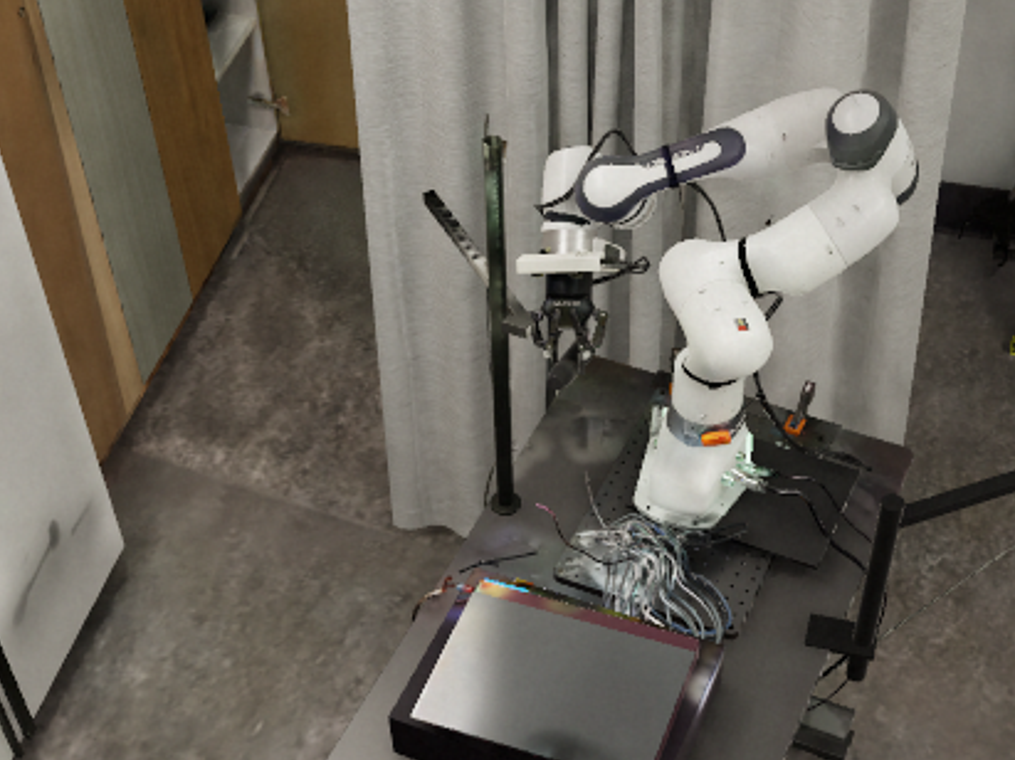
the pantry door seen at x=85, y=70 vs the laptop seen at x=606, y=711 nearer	the laptop
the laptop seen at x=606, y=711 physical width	35 cm
